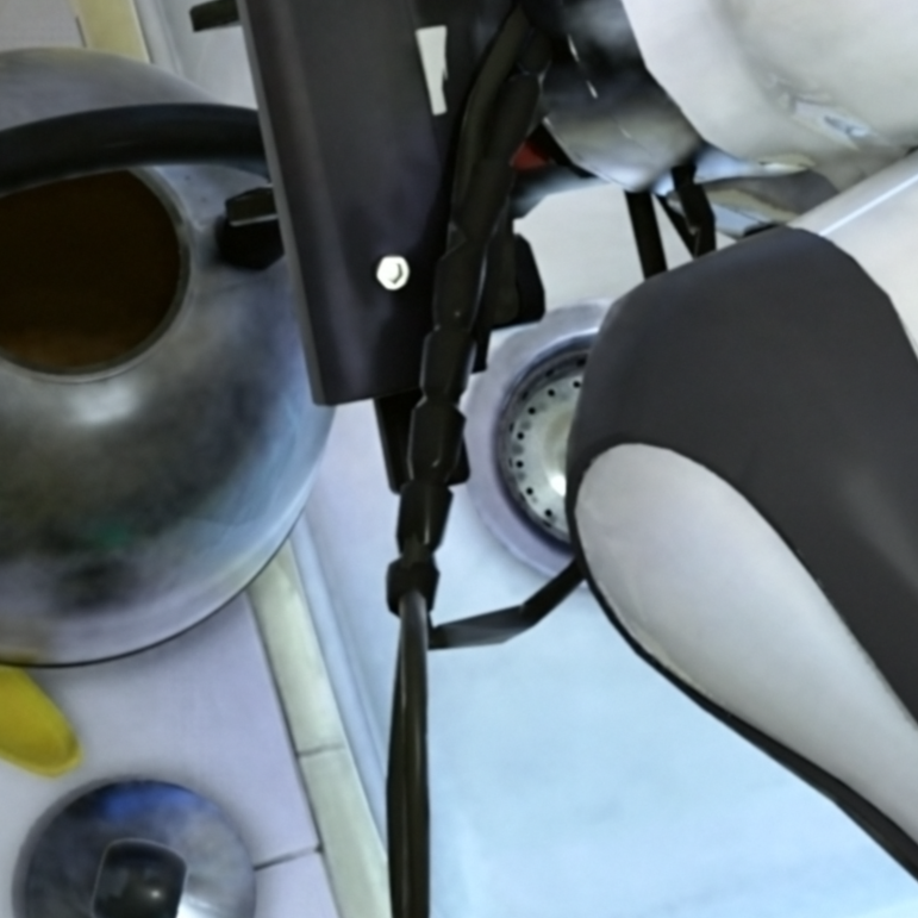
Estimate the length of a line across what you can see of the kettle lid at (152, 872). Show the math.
Real span ≈ 7.3 cm
Endpoints: (27, 872), (254, 872)
Apparent span = 254 − 27 = 227 px
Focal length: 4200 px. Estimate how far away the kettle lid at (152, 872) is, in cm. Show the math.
Distance = focal length × real span / apparent span = 4200 × 7.3 / 227 = 135.1 cm
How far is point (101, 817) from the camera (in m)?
1.342
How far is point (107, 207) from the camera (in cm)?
141.1
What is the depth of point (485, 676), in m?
1.557
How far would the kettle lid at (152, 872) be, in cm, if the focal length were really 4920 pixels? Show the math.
Distance = focal length × real span / apparent span = 4920 × 7.3 / 227 = 158.2 cm
